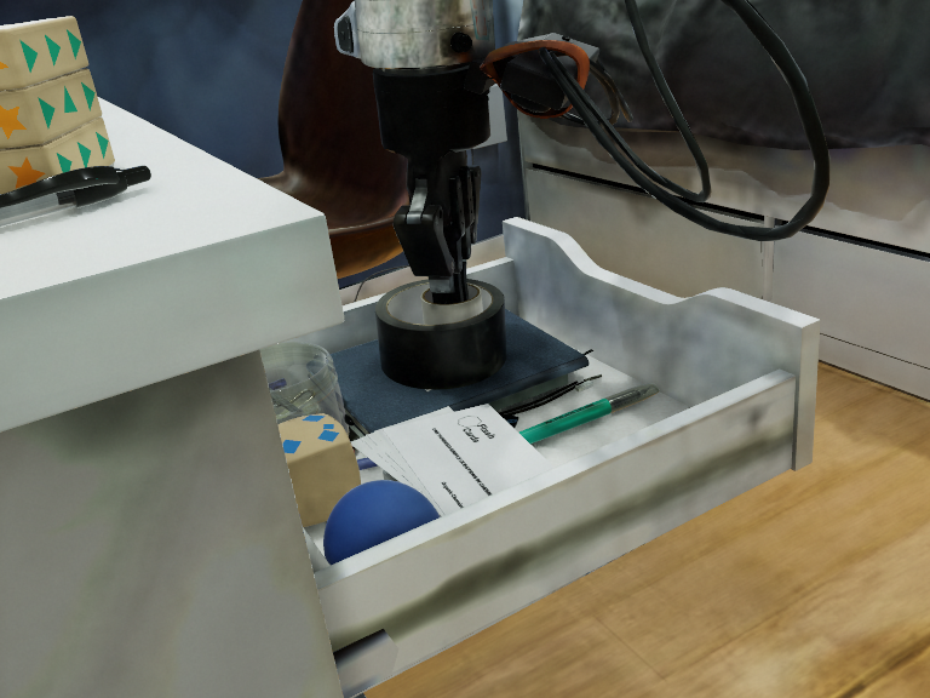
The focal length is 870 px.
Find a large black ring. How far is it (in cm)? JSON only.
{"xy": [454, 352], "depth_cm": 61.1}
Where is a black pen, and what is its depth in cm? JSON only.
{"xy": [95, 189], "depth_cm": 28.6}
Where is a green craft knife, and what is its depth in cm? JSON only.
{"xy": [629, 396], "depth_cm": 62.0}
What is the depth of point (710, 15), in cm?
160.2
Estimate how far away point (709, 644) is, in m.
1.054
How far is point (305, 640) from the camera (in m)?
0.370
